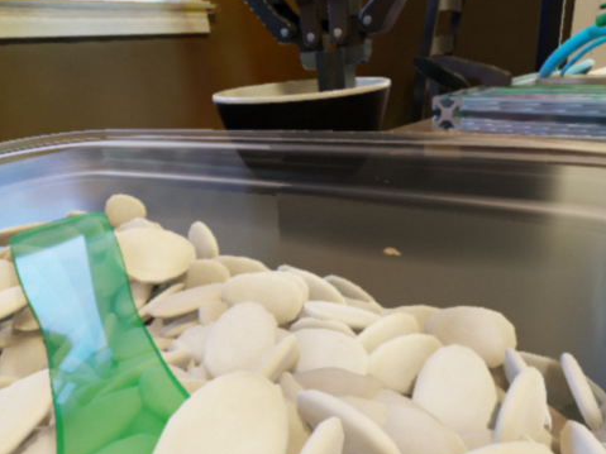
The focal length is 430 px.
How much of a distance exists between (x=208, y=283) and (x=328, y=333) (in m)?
0.040

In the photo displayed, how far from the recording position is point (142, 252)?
10.3 centimetres

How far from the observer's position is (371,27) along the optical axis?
0.245 m

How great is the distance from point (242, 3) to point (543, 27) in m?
1.106

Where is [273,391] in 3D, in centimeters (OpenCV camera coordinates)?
(-0.3, 2.0, 5.2)

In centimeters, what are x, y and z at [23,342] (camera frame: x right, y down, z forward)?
(-5.8, 2.4, 9.2)

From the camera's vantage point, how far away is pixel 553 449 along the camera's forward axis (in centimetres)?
5.6

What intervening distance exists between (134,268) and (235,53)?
1.539 meters

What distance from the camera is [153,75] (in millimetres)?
1265

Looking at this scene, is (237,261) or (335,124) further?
(335,124)

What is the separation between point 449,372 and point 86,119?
1252 millimetres

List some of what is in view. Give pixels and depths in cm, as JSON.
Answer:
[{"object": "seed", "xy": [328, 377], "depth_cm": 6.6}]

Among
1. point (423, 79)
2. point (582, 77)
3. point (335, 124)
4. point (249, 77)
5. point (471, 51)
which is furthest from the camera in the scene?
point (471, 51)

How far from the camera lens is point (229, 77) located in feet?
4.900

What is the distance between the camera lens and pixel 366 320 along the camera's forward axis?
0.080 metres

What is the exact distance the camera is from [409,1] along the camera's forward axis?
196.8 cm

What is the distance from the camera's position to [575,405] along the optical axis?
0.073 meters

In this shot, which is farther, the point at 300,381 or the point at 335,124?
the point at 335,124
